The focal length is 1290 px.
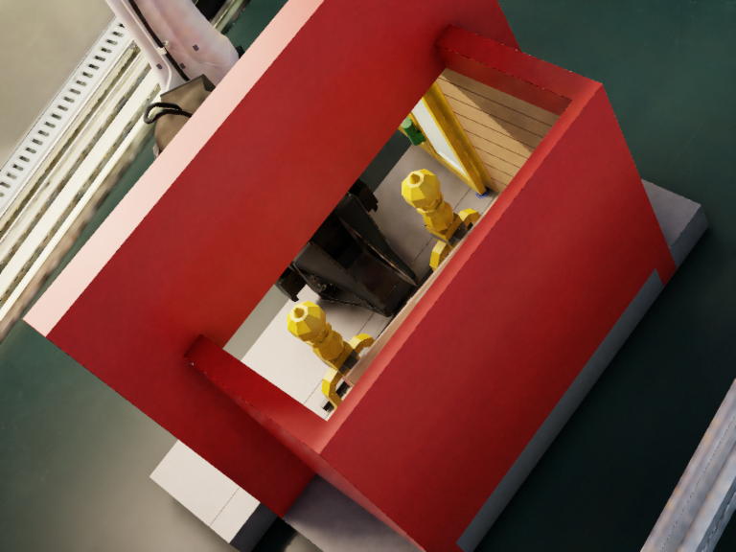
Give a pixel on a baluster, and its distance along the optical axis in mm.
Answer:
(449, 220), 933 mm

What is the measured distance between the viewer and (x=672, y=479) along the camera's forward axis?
2.899 feet

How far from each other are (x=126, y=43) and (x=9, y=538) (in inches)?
20.96

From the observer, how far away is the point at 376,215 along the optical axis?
1060mm

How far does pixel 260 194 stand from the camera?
793 mm

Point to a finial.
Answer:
(419, 183)

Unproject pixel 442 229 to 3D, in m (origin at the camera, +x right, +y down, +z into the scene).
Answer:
(0.054, -0.034, 0.938)

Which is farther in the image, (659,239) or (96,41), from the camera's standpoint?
(96,41)

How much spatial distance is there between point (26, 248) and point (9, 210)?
0.061 m

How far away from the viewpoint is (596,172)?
81.9cm

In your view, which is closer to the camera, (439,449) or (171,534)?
(439,449)

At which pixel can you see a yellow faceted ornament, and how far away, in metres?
[333, 347], 0.910 metres

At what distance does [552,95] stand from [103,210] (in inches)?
22.56

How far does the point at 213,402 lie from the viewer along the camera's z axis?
84.3cm

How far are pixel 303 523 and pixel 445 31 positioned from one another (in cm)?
36.8

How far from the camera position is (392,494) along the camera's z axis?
2.636 ft

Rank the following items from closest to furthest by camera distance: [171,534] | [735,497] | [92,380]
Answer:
1. [735,497]
2. [171,534]
3. [92,380]

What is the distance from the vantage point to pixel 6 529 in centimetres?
109.0

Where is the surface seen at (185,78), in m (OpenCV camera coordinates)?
(-0.144, -0.156, 1.019)

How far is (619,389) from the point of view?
932 mm
